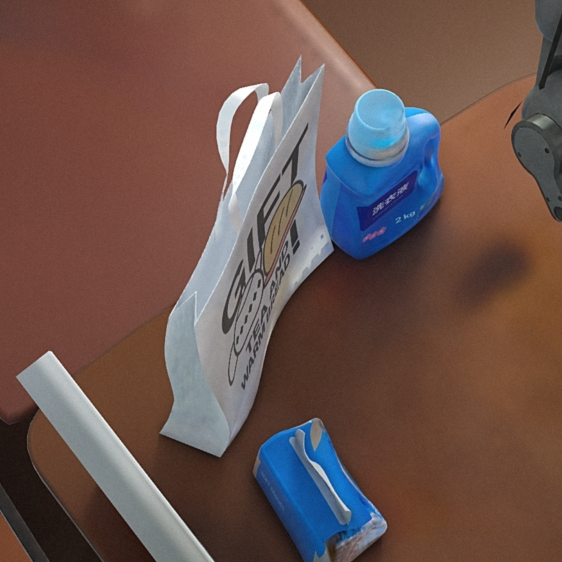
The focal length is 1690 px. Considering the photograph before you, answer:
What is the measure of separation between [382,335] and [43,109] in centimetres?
52.3

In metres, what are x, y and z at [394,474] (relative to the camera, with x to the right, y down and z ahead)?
(0.118, 0.202, 1.758)

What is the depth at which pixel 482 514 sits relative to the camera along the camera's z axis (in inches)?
68.46

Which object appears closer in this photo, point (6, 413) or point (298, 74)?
point (298, 74)

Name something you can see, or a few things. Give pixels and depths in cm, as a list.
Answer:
- blue tissue pack (306, 451): 169.3 cm
- white gift bag (218, 367): 158.4 cm
- blue detergent jug (366, 214): 177.3 cm

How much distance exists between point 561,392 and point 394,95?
373 millimetres

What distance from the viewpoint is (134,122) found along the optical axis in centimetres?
203.7

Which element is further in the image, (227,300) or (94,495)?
(94,495)

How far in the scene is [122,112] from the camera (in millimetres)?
2043

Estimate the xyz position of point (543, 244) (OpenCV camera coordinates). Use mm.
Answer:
(291, -41, 1872)

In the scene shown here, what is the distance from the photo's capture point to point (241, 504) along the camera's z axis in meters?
1.745

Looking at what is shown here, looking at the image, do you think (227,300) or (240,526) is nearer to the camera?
(227,300)

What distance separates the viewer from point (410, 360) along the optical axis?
5.949 ft

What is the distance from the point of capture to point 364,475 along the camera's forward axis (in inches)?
69.19

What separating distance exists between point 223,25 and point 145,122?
16.8 centimetres

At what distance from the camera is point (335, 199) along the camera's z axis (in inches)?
70.21

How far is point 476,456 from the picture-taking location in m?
1.766

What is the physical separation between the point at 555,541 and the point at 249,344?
0.375m
